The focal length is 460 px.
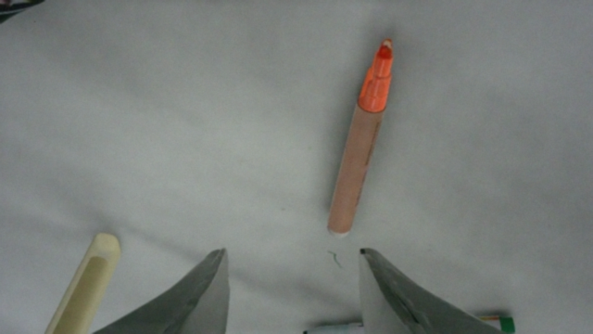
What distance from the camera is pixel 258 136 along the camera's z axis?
0.648 feet

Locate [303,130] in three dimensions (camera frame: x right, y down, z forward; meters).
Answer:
(0.003, -0.015, 0.192)

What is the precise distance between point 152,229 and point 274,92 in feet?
0.404

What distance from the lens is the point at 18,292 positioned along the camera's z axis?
0.334 meters

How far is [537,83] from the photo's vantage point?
164 millimetres

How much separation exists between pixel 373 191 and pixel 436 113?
0.051 metres

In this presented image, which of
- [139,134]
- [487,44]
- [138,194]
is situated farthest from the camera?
[138,194]

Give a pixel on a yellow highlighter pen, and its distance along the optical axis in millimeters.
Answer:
(88,293), 236 millimeters

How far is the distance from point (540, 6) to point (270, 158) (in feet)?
0.383

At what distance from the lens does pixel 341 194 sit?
0.201m

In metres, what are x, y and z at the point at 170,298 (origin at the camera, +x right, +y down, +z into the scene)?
(-0.028, 0.029, 0.101)

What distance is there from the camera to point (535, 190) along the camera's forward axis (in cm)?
20.2

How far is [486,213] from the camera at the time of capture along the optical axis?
216 mm

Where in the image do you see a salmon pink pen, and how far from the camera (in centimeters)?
(361, 151), 18.1 centimeters

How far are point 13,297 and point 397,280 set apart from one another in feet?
1.097

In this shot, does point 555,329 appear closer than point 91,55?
No

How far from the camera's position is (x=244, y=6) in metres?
0.156

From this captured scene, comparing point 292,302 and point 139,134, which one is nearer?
point 139,134

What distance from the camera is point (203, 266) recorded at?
0.126 m
